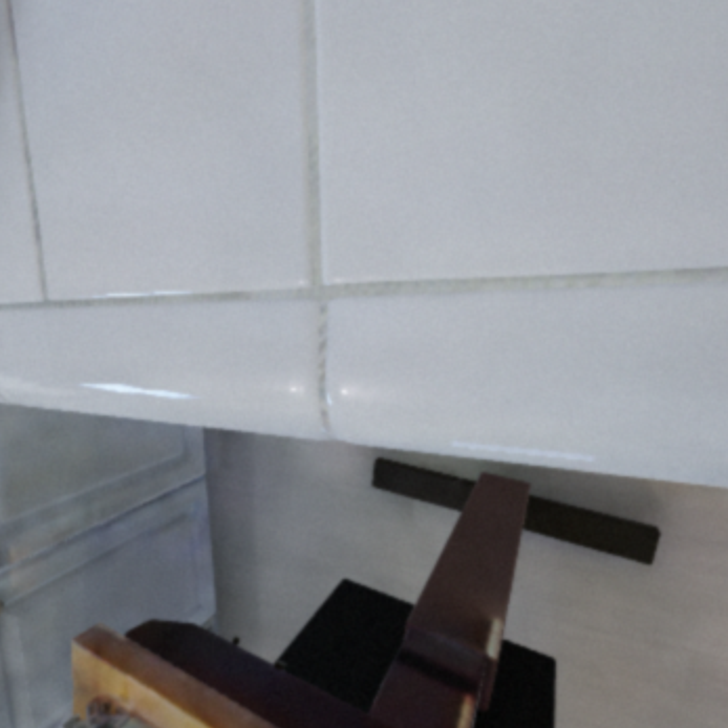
**Next, the distance between pixel x=355, y=494 and pixel x=137, y=437. In centimetres, please.**
Around 54.3 centimetres.

**what is distance of pixel x=521, y=319 to the camera
In centimetres, please.**
Maybe 10.4 centimetres.

**farther from camera: pixel x=561, y=582 or pixel x=301, y=468?**
pixel x=301, y=468

**Would you say pixel x=355, y=494 sits under 200 centimetres away from the camera?**
Yes.

**closer to camera: pixel x=3, y=422 or pixel x=586, y=586?**
Pixel x=3, y=422 is closest.

**Looking at this photo, what's the depth of pixel x=137, y=437? In centimetres, please.**
Looks like 100.2 centimetres.

